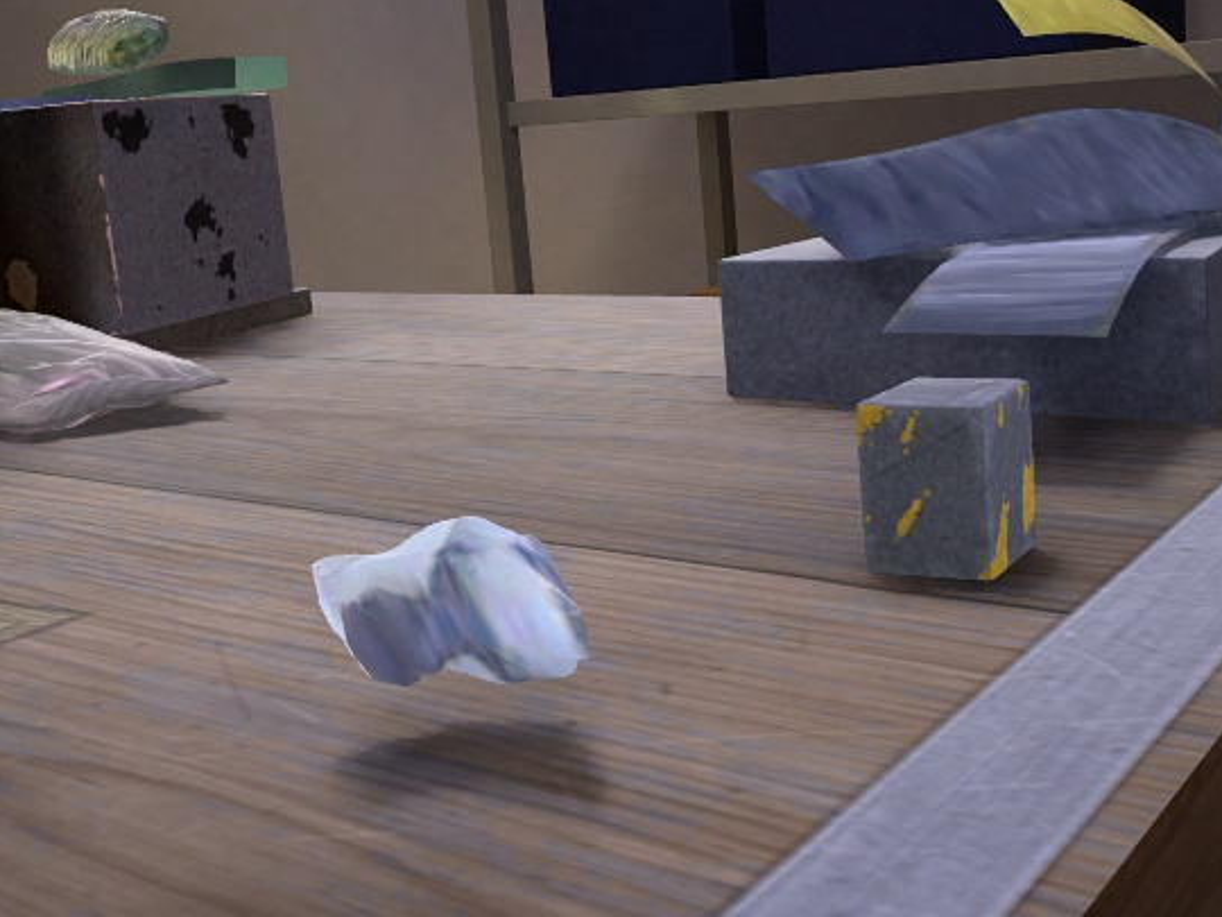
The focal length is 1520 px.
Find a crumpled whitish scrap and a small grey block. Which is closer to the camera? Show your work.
Crumpled whitish scrap: at (412, 614), depth: about 14.0 cm
Small grey block: at (917, 467), depth: about 18.1 cm
Comparison: 14.0 < 18.1
Answer: crumpled whitish scrap
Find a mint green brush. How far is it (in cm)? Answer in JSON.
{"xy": [139, 41], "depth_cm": 48.2}
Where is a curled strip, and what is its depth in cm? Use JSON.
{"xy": [1152, 157], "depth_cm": 27.7}
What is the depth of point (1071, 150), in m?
0.277
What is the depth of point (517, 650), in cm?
14.0
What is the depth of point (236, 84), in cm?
39.8
